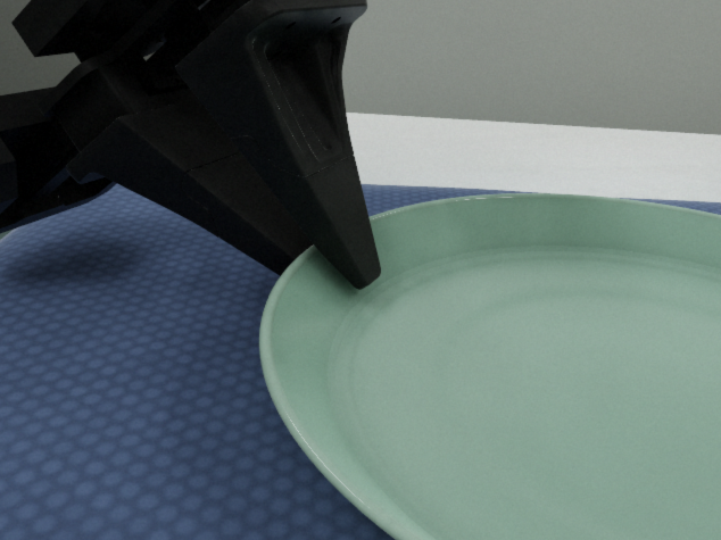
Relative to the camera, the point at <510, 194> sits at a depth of 26.7 centimetres.
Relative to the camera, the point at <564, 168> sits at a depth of 61.1 centimetres.
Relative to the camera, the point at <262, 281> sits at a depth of 25.5 centimetres.
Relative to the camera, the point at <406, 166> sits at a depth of 59.2 centimetres.
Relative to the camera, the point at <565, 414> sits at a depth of 18.0 centimetres.
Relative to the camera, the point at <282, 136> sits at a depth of 18.7 centimetres.
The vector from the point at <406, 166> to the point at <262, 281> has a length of 35.4 centimetres.
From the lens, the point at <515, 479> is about 15.7 centimetres away.
